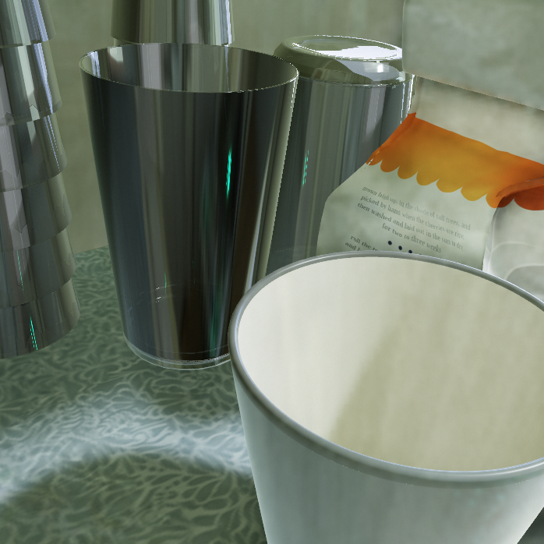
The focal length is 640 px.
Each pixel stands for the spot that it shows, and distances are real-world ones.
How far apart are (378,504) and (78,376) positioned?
200 millimetres

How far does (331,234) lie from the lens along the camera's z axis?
27.8 cm

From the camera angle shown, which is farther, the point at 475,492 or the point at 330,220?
the point at 330,220

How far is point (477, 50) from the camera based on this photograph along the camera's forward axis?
230 mm

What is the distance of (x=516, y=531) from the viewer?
6.14 inches

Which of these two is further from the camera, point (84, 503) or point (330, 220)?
point (330, 220)

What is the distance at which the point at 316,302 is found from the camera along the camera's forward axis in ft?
0.70

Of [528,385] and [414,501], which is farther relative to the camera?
[528,385]

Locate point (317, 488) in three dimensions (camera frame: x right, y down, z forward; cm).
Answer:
(1.0, 4.9, 14.8)

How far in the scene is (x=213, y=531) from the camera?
23.9cm

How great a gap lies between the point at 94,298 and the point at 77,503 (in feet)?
0.46

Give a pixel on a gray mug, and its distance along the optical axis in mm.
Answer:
(473, 397), 216 mm

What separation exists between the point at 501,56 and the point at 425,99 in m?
0.05

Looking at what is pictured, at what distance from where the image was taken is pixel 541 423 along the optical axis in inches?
7.39

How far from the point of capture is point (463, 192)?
238 millimetres

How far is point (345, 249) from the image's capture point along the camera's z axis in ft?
0.89

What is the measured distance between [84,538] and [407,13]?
0.23 meters

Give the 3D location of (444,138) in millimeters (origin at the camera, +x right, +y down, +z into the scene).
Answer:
(72, -56, 262)
